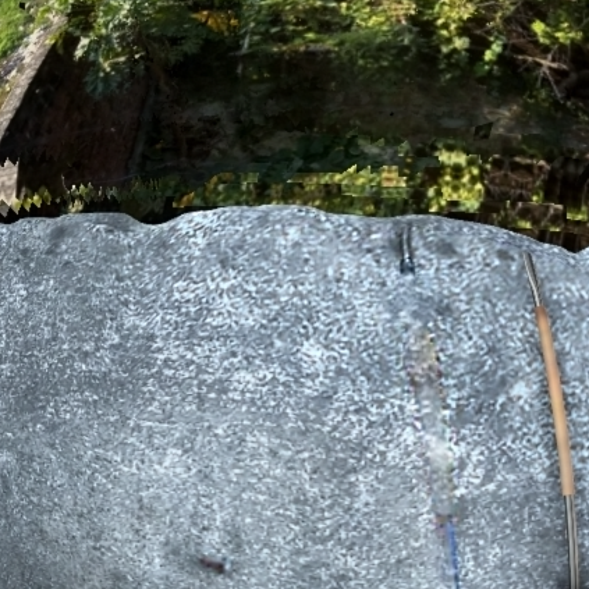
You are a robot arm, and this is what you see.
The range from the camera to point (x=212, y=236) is 240 millimeters.
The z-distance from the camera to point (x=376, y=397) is 195 millimeters.
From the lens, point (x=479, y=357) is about 197 millimeters away.
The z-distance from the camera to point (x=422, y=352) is 199 millimeters.
